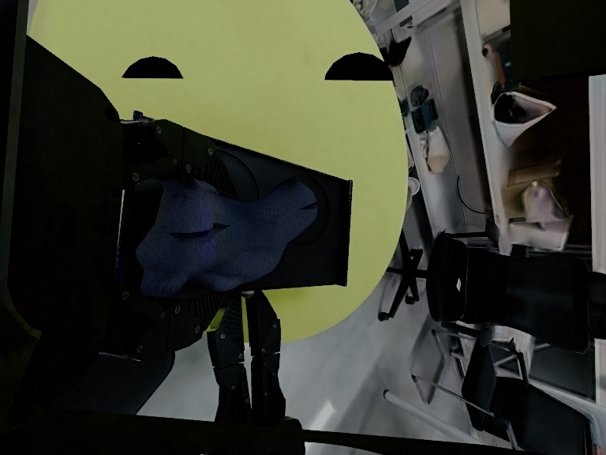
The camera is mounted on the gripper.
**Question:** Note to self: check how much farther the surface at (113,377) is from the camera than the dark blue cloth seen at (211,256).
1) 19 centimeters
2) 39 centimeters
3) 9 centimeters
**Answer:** 2) 39 centimeters

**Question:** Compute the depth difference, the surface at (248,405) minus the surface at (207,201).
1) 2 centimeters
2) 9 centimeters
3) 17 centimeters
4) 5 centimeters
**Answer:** 2) 9 centimeters

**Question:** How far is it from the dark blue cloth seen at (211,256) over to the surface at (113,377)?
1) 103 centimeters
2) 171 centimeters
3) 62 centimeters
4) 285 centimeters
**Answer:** 3) 62 centimeters

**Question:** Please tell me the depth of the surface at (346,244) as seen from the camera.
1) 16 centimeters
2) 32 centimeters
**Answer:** 2) 32 centimeters

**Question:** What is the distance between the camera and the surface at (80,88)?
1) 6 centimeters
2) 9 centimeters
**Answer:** 1) 6 centimeters

